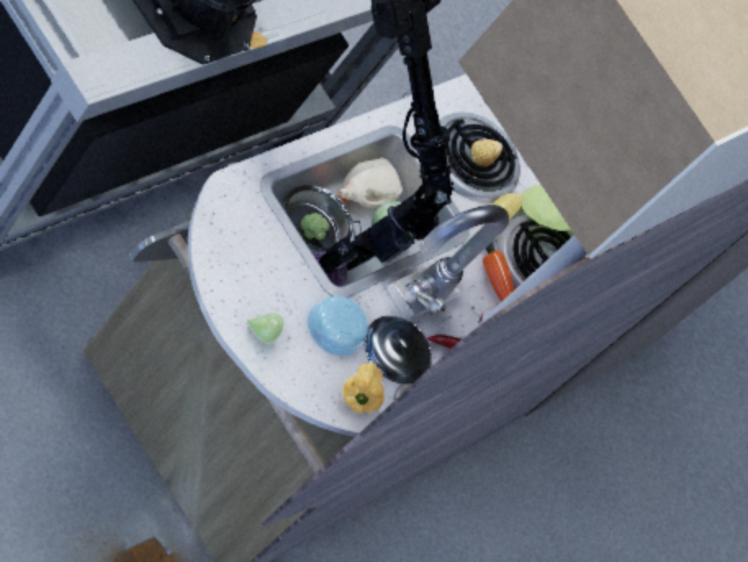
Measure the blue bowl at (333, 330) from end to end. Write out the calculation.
True size ≈ 7.5 cm
Edge pixels: (307, 326), (368, 326)
Size in pixels = 368 - 307 = 61 px
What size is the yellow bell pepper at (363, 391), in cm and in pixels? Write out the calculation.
True size ≈ 5.8 cm
Edge pixels: (363, 364), (363, 410)
Size in pixels = 410 - 364 = 46 px
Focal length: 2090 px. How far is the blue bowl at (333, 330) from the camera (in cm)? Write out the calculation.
Distance = focal length · true size / size in pixels = 2090 · 7.5 / 61 = 257.0 cm
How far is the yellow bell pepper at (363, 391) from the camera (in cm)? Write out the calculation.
Distance = focal length · true size / size in pixels = 2090 · 5.8 / 46 = 263.5 cm
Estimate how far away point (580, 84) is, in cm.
216.3
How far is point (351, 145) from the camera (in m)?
2.740
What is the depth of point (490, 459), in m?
3.322
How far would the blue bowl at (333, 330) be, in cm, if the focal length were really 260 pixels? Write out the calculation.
Distance = focal length · true size / size in pixels = 260 · 7.5 / 61 = 32.0 cm
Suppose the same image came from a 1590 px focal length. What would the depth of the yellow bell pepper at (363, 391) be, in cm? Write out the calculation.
Distance = focal length · true size / size in pixels = 1590 · 5.8 / 46 = 200.5 cm
